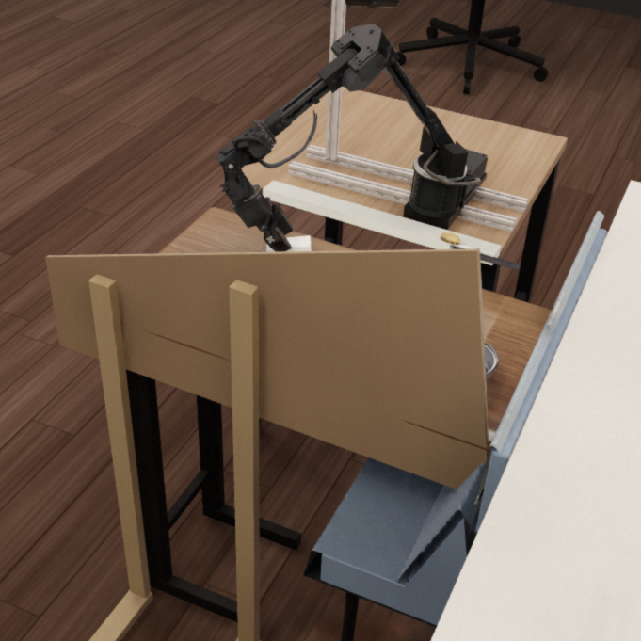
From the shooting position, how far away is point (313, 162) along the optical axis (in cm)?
194.0

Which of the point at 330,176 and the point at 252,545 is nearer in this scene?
the point at 252,545

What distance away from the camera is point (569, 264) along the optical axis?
2910 mm

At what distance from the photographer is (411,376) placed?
128.7 cm

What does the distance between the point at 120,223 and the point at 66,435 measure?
93.9cm

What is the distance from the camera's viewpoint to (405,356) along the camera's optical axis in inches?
50.14

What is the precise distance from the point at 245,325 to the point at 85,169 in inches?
82.52

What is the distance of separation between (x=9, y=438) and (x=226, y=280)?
1.111 meters

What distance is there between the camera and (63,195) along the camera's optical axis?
3124mm

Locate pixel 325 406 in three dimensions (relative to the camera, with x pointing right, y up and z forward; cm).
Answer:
(0.7, -12.3, 139.1)

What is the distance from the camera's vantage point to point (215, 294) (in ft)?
4.492

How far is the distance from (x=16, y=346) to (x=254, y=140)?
1.267 m

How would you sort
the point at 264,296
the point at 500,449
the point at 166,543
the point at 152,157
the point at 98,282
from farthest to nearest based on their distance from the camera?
the point at 152,157 → the point at 166,543 → the point at 98,282 → the point at 264,296 → the point at 500,449

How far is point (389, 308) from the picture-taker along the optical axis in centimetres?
124.3

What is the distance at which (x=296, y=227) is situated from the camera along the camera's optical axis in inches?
119.01

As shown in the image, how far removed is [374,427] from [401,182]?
2.206 feet

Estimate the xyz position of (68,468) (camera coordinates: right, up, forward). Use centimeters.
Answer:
(-56.0, -32.8, 216.5)

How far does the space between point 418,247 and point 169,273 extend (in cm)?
166.0

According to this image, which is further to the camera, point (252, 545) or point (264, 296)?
point (252, 545)

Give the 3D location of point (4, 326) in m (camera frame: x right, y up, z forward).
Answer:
(-0.829, -0.015, 2.569)

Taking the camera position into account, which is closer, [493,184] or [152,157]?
[493,184]

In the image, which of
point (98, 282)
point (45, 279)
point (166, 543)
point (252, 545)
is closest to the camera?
point (98, 282)

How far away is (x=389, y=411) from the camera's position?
1340 mm
